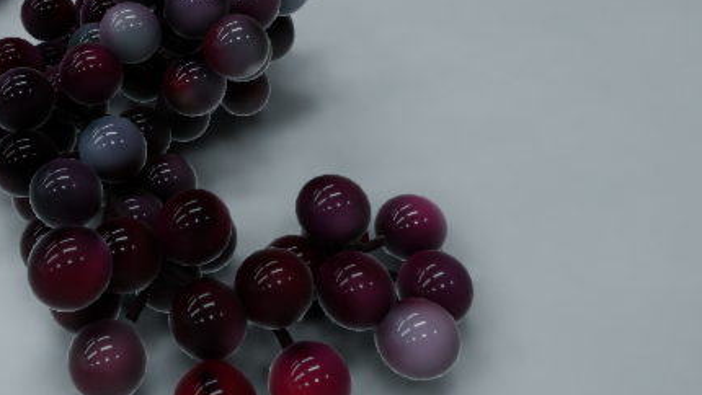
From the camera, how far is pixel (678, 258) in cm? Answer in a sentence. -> From where the picture was taken, pixel (678, 258) is about 22.0 cm away.
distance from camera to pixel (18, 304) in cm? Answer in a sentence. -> From where the picture was taken, pixel (18, 304) is about 16.7 cm away.
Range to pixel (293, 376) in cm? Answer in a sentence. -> The estimated depth of pixel (293, 376) from the camera is 14.9 cm.
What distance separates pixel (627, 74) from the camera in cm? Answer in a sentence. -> Pixel (627, 74) appears at a camera distance of 28.5 cm.
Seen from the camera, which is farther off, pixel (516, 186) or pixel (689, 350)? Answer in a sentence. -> Between pixel (516, 186) and pixel (689, 350), the more distant from the lens is pixel (516, 186).
